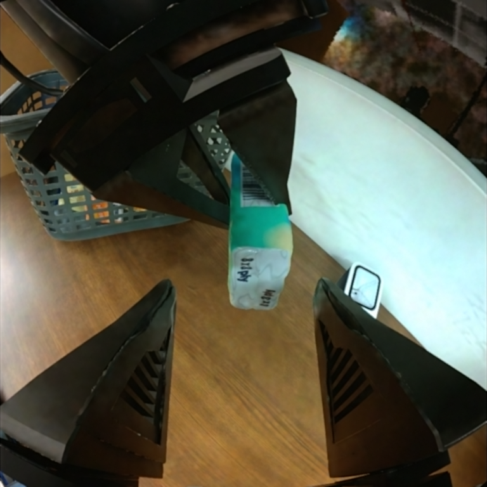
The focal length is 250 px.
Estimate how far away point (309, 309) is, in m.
0.469
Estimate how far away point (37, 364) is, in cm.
24.4
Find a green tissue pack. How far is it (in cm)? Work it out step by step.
Pixel: (265, 259)
Opposite edges: (229, 230), (291, 232)
Size in the image = sqrt((291 - 229)^2 + (232 - 230)^2) = 62 px
Actual size ≈ 2.5 cm
Distance = focal length * actual size / size in the image = 250 * 2.5 / 62 = 10.1 cm
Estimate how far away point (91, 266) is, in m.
0.384
